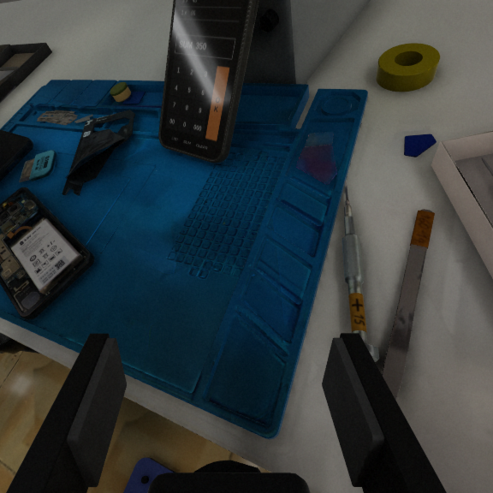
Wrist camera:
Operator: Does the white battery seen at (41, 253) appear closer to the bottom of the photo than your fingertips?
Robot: No.
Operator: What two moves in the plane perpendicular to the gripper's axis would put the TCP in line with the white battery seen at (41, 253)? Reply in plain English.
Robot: It's 154 mm left and 45 mm down.
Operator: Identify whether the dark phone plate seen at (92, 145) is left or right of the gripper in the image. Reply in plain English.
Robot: Left, as far as I can tell.
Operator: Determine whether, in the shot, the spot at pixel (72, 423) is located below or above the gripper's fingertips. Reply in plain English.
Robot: The spot at pixel (72, 423) appears below the gripper's fingertips in the shot.
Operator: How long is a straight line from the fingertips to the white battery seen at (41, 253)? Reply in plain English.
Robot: My estimate: 220 mm.
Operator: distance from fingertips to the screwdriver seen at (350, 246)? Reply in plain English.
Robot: Looks like 128 mm.
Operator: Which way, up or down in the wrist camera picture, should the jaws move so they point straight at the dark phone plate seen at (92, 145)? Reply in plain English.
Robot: Up, in the image.
